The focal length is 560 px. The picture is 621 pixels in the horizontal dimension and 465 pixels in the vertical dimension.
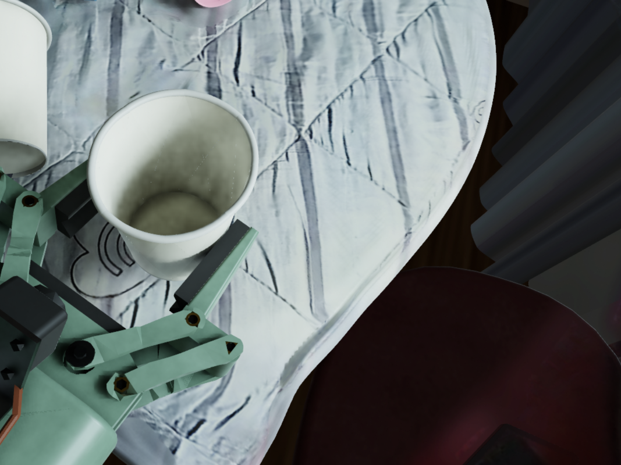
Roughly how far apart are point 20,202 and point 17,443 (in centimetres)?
9.8

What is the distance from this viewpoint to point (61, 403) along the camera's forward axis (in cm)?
19.6

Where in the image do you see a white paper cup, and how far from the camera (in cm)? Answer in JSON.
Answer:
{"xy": [12, 100], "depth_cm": 29.4}

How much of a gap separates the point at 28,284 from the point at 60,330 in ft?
0.06

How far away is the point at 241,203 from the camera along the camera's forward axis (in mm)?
229

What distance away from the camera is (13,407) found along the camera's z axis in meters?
0.18

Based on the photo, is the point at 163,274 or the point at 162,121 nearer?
the point at 162,121

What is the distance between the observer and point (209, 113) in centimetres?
25.4

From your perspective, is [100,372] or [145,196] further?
[145,196]

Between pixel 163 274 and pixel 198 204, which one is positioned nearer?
pixel 163 274

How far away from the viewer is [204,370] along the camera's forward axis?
253mm

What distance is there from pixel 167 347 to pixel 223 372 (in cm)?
2.9

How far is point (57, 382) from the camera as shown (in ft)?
0.68

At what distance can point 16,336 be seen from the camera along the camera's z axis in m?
0.17

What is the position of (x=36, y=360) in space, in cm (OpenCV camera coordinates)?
(-9.3, 4.3, 18.5)

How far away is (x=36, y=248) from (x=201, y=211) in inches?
3.53

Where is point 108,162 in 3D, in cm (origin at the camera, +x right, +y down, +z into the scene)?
(-8.9, -3.1, 24.2)

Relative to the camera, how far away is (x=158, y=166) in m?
0.29
